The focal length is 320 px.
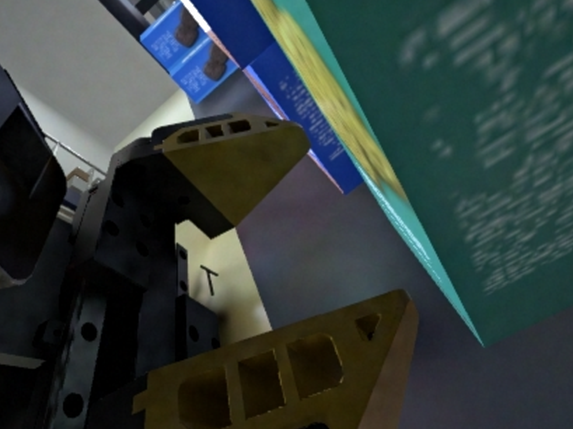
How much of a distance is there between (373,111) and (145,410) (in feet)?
0.228

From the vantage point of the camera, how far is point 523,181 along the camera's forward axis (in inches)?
2.66

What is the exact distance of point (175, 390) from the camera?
66 millimetres

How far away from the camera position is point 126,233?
118 millimetres

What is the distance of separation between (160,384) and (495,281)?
0.093 metres

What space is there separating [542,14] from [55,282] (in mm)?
136

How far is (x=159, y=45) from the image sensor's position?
0.427 m

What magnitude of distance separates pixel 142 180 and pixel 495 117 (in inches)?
5.18

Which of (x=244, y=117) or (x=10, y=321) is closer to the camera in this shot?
(x=10, y=321)

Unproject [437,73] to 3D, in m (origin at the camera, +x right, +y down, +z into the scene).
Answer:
(0.021, -0.020, 0.045)

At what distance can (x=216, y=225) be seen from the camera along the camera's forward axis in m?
0.169

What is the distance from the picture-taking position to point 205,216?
0.163 meters

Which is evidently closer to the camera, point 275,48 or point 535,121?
point 535,121

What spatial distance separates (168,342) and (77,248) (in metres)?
0.046

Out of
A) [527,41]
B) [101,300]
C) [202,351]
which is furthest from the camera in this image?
[202,351]

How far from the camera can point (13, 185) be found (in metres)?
0.068

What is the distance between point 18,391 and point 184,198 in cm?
9.2

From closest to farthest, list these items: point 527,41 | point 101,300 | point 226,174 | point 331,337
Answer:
1. point 527,41
2. point 331,337
3. point 101,300
4. point 226,174

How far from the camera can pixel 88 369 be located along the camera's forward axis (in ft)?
0.296

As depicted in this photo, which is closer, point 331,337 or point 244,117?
point 331,337

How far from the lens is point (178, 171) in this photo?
0.463 ft

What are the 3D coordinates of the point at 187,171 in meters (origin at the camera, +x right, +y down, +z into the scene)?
(-0.046, -0.020, 0.142)

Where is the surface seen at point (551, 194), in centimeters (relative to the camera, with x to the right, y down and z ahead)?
(5.8, -0.5, 7.4)
